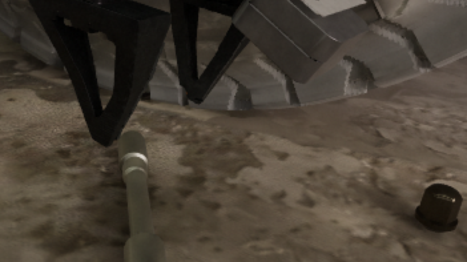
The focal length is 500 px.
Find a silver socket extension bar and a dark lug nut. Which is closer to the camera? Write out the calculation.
Silver socket extension bar: pixel (151, 248), depth ≈ 24.9 cm
Dark lug nut: pixel (441, 210), depth ≈ 30.9 cm
Comparison: 24.9 < 30.9
Answer: silver socket extension bar
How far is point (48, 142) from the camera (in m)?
0.39
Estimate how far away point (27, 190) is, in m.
0.33
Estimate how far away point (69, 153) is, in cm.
37.9
